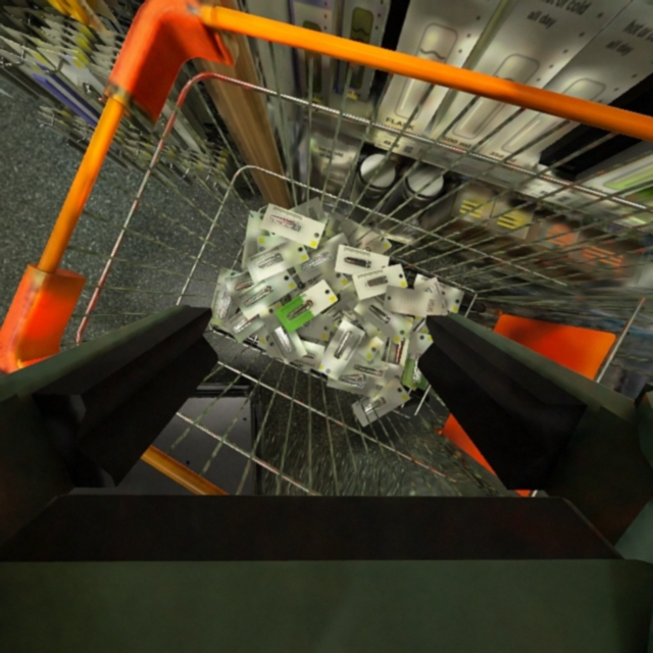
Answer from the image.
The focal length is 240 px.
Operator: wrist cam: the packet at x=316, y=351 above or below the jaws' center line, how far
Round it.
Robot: Jog 19 centimeters down.
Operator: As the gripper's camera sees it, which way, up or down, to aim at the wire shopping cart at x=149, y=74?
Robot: Head up to aim at the wire shopping cart at x=149, y=74.
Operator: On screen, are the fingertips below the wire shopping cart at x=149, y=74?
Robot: Yes.
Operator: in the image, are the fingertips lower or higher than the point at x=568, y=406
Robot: The fingertips are higher in the image.
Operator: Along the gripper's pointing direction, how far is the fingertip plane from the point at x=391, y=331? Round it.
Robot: Around 37 centimeters forward.
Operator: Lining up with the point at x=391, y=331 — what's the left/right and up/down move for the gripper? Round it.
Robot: The offset is 15 centimeters right and 15 centimeters down.
